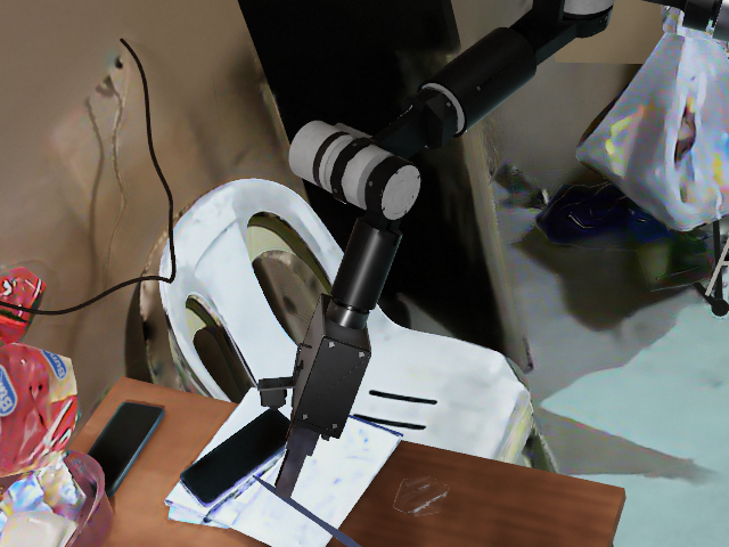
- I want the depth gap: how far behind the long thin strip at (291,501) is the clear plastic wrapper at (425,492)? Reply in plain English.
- Subtracting the depth of the long thin strip at (291,501) from that of the clear plastic wrapper at (425,492) gives 0.30 m.
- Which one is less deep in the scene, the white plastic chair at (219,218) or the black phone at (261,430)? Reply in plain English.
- Of the white plastic chair at (219,218) and the black phone at (261,430), the shallower in depth is the black phone.
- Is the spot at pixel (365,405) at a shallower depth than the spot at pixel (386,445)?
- No.
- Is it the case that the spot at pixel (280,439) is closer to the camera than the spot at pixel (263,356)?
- Yes.
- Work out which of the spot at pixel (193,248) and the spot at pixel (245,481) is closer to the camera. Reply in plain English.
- For the spot at pixel (193,248) versus the spot at pixel (245,481), closer to the camera is the spot at pixel (245,481).
